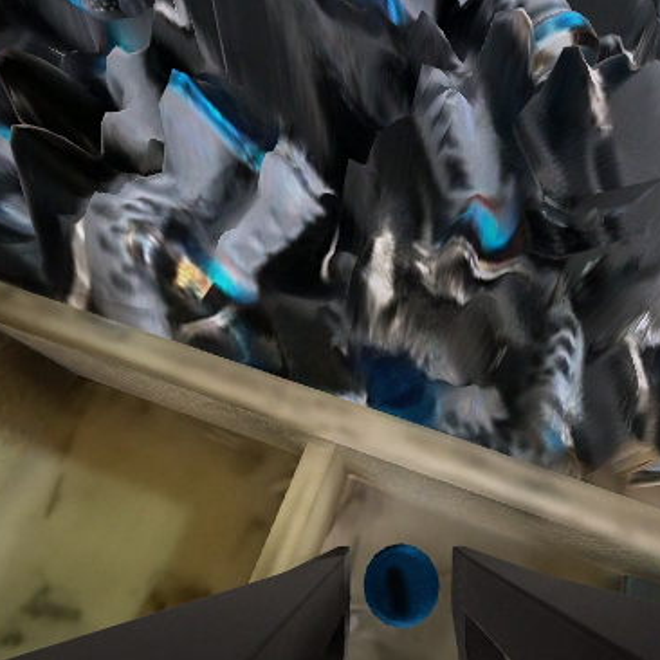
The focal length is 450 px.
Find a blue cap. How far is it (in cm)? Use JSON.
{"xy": [386, 577], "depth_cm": 9.1}
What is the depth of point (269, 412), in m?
0.078
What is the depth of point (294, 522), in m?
0.074
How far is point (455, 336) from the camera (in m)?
0.094
